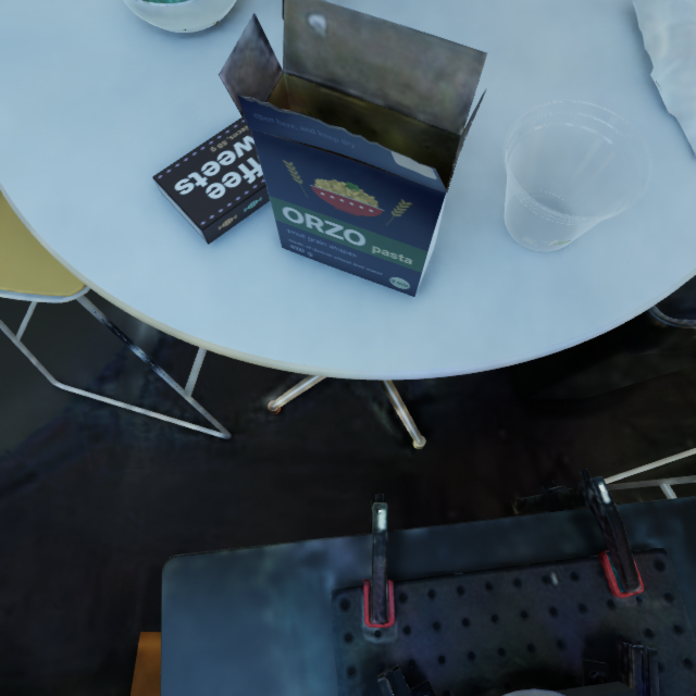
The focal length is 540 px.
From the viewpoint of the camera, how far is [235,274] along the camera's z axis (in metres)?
0.40

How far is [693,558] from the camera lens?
0.49 m

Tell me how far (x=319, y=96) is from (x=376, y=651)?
42.8cm

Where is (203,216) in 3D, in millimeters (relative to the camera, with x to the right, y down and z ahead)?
(-106, -97, 394)

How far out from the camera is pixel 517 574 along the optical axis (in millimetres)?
472

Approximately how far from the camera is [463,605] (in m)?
0.46

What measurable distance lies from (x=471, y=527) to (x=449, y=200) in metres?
0.29

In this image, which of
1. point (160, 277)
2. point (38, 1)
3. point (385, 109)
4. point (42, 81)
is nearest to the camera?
point (385, 109)

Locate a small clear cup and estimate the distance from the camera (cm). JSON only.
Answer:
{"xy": [605, 166], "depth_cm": 37.8}

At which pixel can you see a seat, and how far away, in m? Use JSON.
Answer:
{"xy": [33, 263], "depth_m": 0.724}

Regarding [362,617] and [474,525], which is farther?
[474,525]

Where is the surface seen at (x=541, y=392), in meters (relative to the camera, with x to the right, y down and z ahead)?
(0.474, 0.108, 1.316)

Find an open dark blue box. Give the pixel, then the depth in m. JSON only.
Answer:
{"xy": [338, 204], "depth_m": 0.323}

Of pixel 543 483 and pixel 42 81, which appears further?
pixel 543 483

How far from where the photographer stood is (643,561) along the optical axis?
0.47 metres

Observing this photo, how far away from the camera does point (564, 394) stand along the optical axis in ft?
4.41

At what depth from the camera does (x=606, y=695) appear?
0.40 m

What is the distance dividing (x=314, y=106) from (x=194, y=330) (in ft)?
0.57

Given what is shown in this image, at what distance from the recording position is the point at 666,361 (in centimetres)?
95.2

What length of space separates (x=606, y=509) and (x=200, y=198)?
0.42 meters
